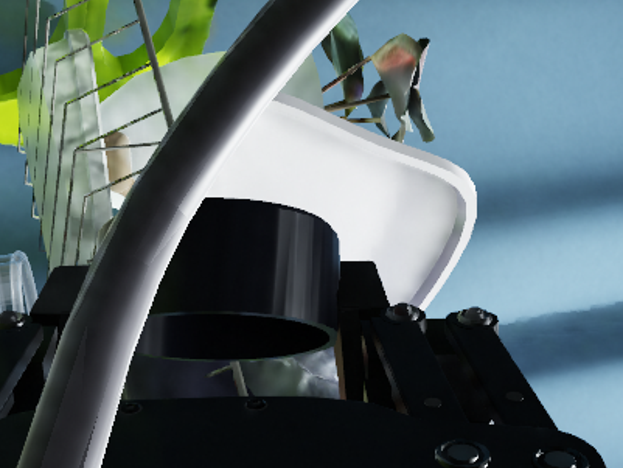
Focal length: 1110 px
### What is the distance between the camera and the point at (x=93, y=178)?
About 56.6 cm from the camera.

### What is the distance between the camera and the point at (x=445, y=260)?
About 54.6 cm from the camera.

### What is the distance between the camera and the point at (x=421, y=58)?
About 60.0 cm from the camera.

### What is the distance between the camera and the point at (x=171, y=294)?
About 16.2 cm from the camera.

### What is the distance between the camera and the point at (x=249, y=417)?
About 12.9 cm from the camera.

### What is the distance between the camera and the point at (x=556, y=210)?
About 91.1 cm from the camera.

